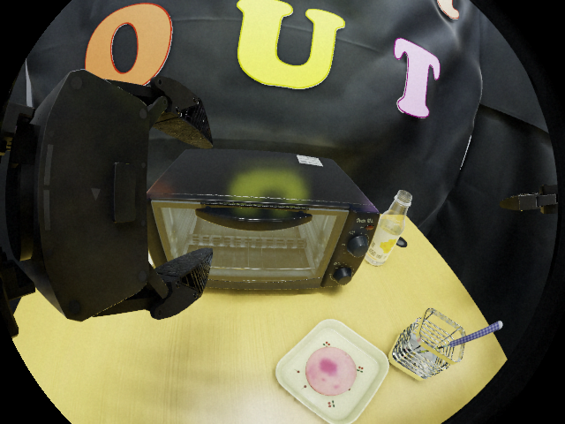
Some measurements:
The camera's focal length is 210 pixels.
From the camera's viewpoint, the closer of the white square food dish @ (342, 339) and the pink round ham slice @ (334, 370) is the pink round ham slice.
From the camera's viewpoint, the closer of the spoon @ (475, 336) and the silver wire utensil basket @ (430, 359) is the spoon.
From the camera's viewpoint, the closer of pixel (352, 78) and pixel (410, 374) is pixel (410, 374).
